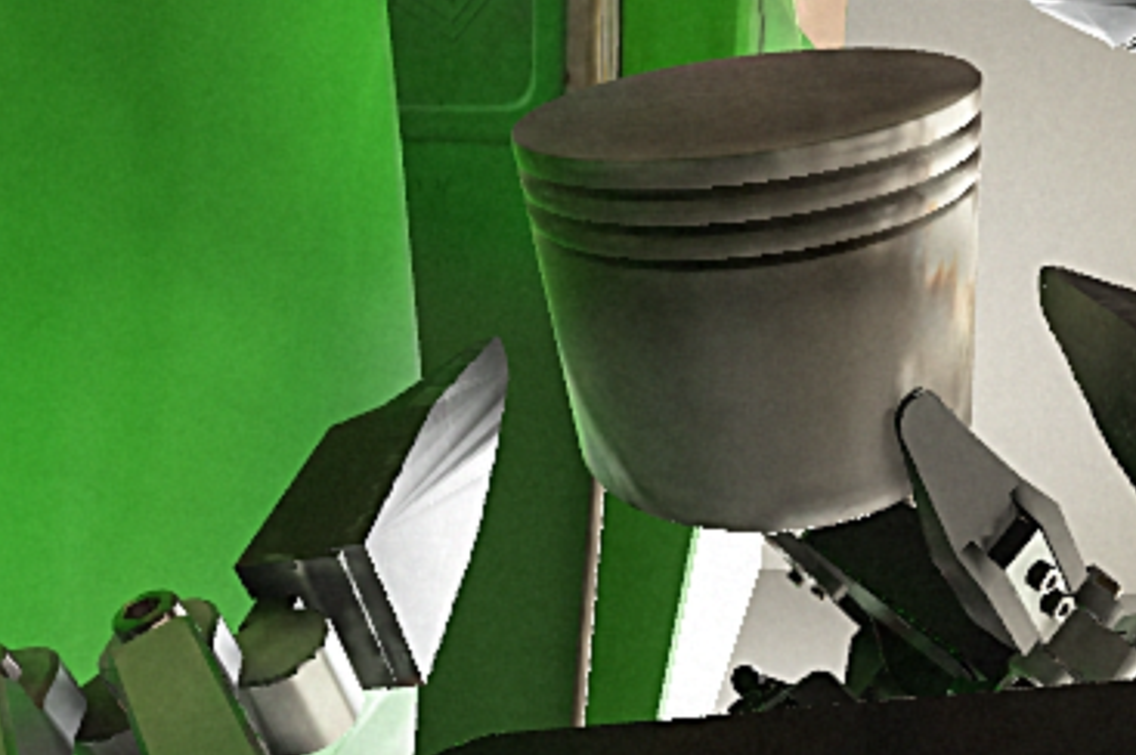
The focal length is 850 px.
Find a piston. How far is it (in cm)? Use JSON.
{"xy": [769, 193], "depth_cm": 11.1}
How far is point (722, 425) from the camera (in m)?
0.128
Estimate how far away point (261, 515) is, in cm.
21.8
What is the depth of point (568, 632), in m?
0.982
